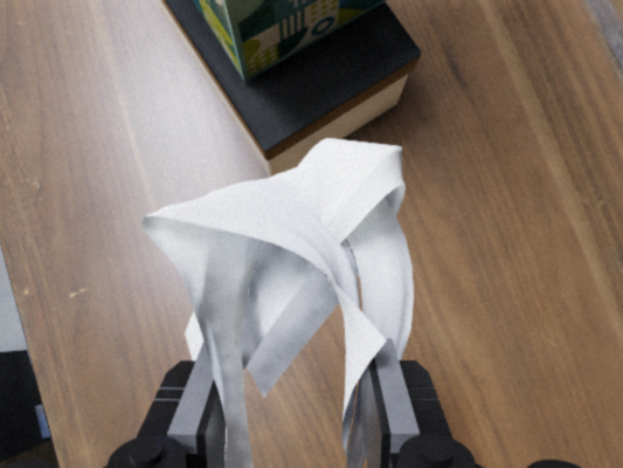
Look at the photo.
Operator: Need depth of the black-lidded white box near x=346, y=54 from the camera.
Robot: 14.0 in.
Operator: Length of the straight line joining the black-lidded white box near x=346, y=54 and the spot at pixel x=329, y=59?
Robot: 0.4 in.
Operator: What's the distance to the white tissue near x=288, y=286 from the camera position?
Robot: 5.5 in.
Operator: Say whether the spot at pixel x=157, y=367 is located less than 26 in from the camera that shot this. (yes/no)
Robot: Yes.
Operator: Give the 3D distance separating the spot at pixel x=157, y=367 and the white tissue near x=288, y=286.
Robot: 11.6 in.
Operator: I need to know: is the spot at pixel x=614, y=231 over 22 in from the camera? (yes/no)
Robot: No.
Operator: How far away does the spot at pixel x=535, y=220 sit from the point where this was shot?
Robot: 16.6 in.
